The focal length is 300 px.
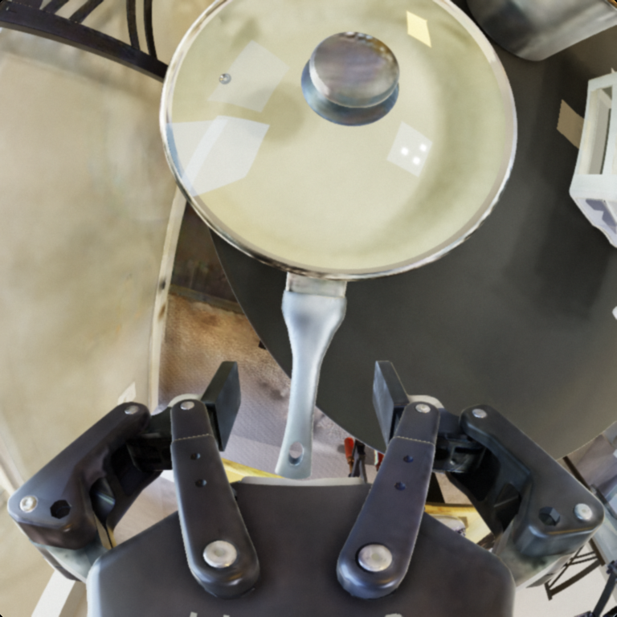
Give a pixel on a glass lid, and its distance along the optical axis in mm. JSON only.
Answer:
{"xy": [306, 138], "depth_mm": 161}

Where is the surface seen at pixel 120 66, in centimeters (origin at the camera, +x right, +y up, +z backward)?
(-37.8, 48.8, -37.7)

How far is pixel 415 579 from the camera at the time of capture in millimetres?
35

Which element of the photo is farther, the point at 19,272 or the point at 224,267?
the point at 19,272

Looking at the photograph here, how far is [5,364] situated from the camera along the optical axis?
0.33 meters

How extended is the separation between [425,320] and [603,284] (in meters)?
0.30

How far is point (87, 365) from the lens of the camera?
637 millimetres

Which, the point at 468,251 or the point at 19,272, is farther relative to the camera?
the point at 19,272

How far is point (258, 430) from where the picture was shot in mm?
1293

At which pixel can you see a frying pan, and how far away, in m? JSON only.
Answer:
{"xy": [310, 334], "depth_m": 0.227}

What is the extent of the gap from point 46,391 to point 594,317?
1.02 m

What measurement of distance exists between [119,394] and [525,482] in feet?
3.64

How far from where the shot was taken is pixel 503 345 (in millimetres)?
306

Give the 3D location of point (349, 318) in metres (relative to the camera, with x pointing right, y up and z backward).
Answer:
(0.042, -0.010, -0.299)

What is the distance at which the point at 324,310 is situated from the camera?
0.745 feet

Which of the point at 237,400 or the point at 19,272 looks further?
the point at 19,272

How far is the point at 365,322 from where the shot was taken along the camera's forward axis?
300 millimetres

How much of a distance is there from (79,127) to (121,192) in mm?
237

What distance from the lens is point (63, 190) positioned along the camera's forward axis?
0.40m
